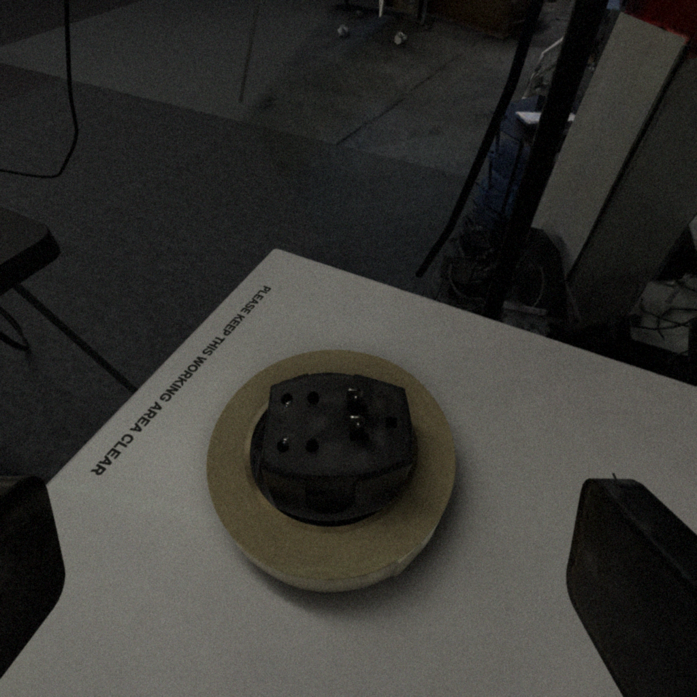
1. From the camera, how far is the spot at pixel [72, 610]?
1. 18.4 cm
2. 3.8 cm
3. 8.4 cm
1. 18.4 cm
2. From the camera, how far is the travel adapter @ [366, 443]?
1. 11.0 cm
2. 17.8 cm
2. 17.8 cm
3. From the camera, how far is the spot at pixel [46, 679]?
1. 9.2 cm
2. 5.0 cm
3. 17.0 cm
3. 17.0 cm
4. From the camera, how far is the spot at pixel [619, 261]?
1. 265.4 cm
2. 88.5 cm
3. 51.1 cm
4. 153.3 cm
2. 88.5 cm
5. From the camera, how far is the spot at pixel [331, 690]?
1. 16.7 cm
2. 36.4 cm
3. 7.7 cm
1. 16.7 cm
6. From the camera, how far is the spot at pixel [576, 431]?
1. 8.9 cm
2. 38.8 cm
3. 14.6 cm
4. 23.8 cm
4. 23.8 cm
